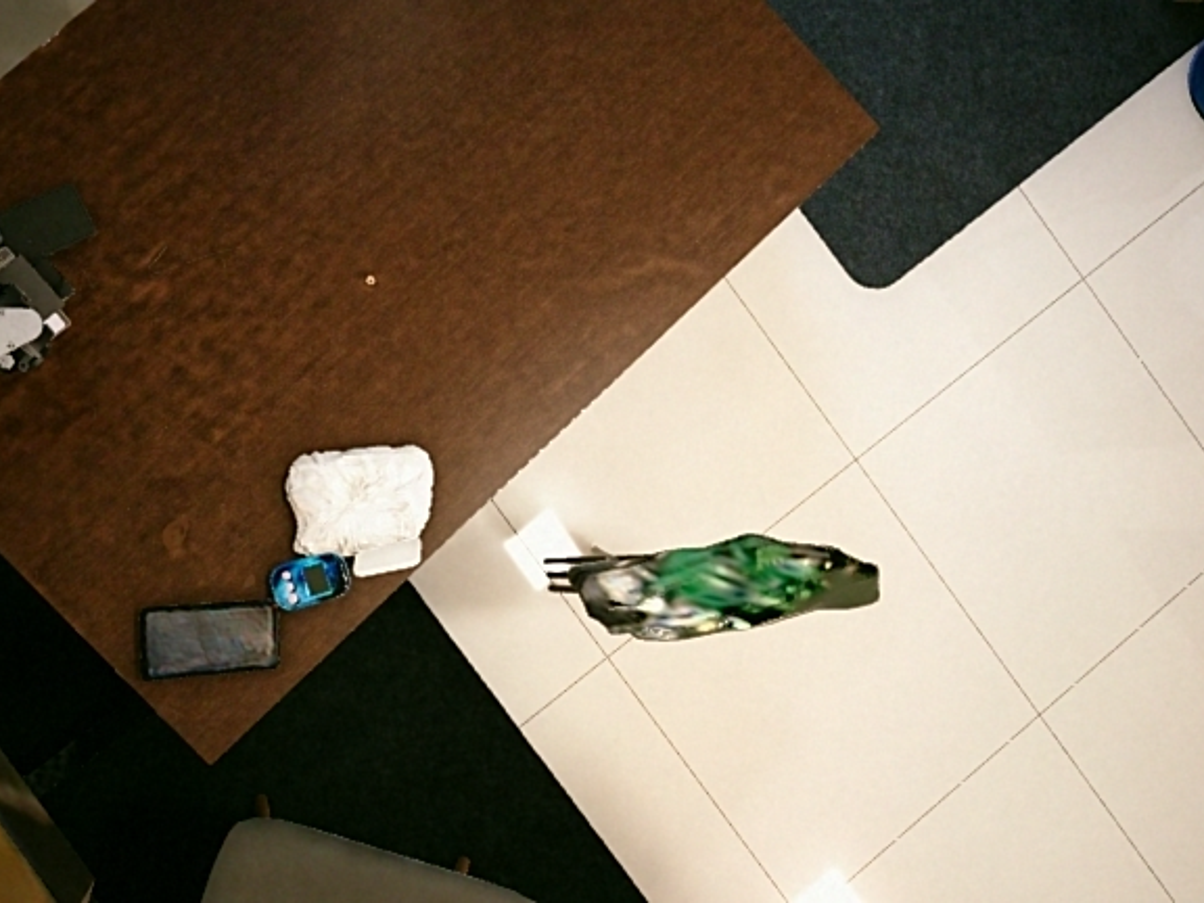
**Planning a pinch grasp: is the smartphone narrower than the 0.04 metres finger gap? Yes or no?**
no

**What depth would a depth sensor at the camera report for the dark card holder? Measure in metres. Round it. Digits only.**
1.3

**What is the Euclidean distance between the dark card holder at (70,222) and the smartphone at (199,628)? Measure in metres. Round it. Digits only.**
0.5

